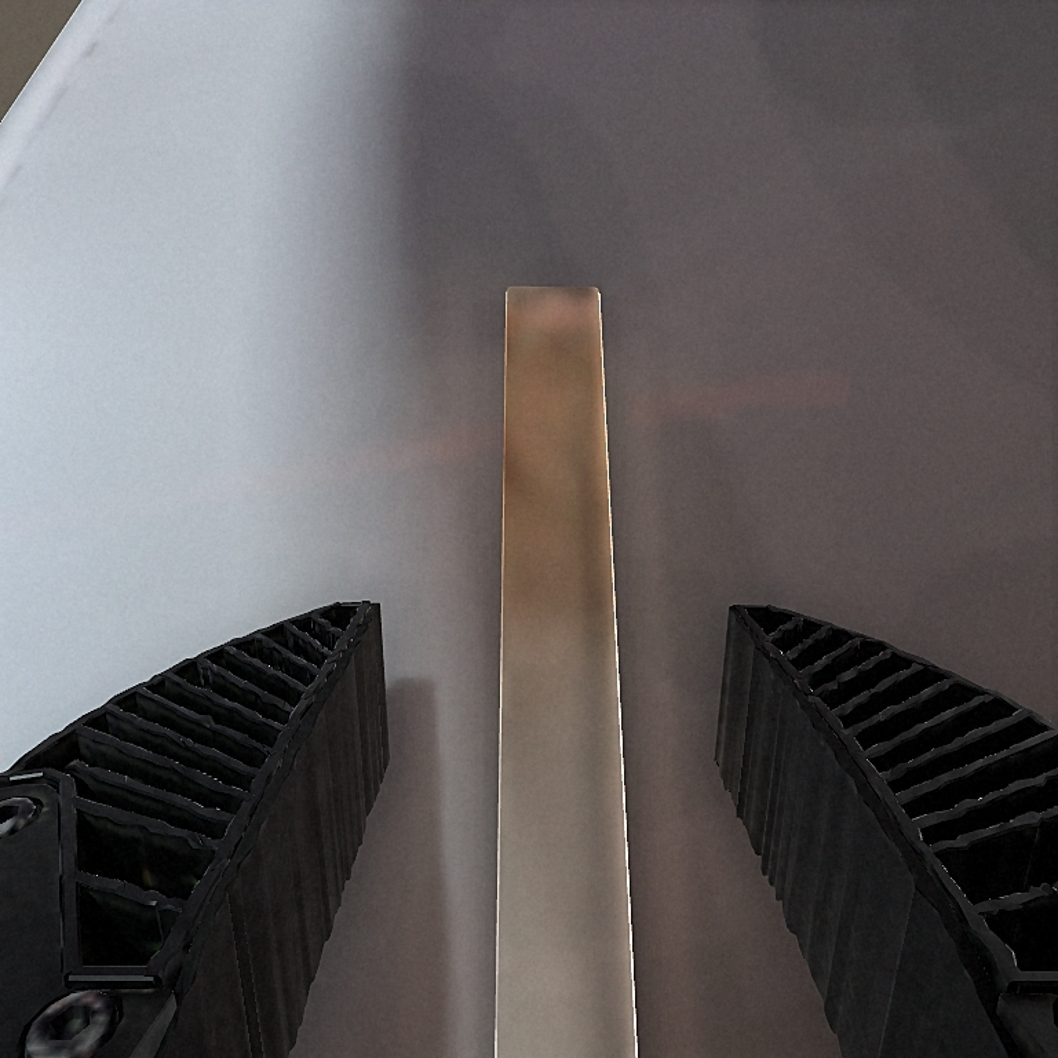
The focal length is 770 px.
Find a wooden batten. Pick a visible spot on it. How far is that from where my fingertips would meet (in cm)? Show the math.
Where the fingertips would meet: pixel (552, 678), depth: about 11.3 cm
Wooden batten: pixel (571, 571), depth: about 11.9 cm
Ahead = object depth - fingertip depth = 11.9 - 11.3 = 0.6 cm
Right of the fingertips: about 0.3 cm
Down from the fingertips: about -1.5 cm
Distance = sqrt(ahead^2 + right^2 + down^2) = sqrt(0.6^2 + 0.3^2 + (-1.5)^2) = 1.6 cm
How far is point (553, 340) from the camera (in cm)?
13.7
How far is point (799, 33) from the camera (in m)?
0.200
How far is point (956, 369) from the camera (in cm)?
15.6
